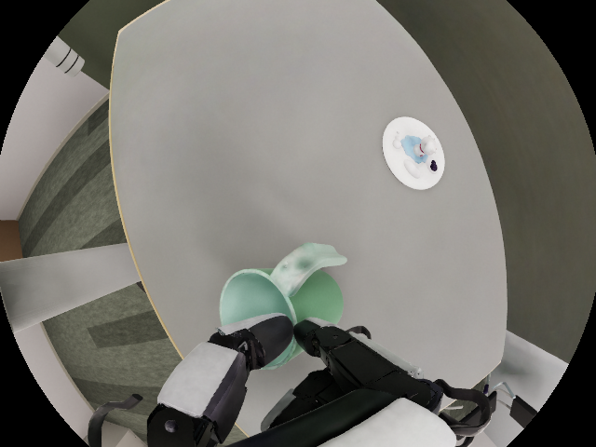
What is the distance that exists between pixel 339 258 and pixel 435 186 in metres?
0.203

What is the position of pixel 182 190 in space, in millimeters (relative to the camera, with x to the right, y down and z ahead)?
(-156, -45, 252)

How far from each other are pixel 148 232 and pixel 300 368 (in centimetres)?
29.7

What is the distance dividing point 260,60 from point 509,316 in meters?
0.947

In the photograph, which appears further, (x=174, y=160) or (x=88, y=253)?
(x=88, y=253)

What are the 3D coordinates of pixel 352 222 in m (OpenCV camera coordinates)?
(0.068, -0.002, 0.255)

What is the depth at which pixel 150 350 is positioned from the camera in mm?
1044

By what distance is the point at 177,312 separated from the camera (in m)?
0.255

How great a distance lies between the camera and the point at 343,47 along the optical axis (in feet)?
0.820

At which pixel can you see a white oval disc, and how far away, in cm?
[422, 155], 24.4 cm

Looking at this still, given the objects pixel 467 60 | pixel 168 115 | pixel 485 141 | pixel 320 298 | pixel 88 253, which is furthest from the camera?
pixel 88 253

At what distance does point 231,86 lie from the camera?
250 mm

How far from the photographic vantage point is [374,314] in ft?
0.847

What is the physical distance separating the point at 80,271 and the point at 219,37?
0.684 m

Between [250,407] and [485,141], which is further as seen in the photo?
[485,141]

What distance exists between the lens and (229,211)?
25.3cm

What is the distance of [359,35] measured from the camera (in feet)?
0.818

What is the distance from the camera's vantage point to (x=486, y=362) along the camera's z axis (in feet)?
0.872
